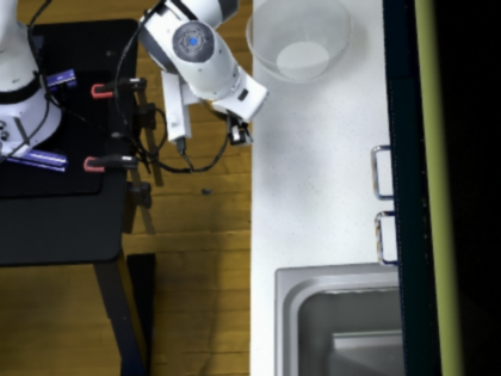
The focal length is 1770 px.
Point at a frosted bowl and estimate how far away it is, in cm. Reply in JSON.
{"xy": [273, 35], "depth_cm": 337.1}
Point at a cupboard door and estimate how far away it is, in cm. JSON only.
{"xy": [418, 352], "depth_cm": 124.4}
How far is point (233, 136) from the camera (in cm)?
300.3
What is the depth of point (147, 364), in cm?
392.6
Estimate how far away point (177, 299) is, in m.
4.127
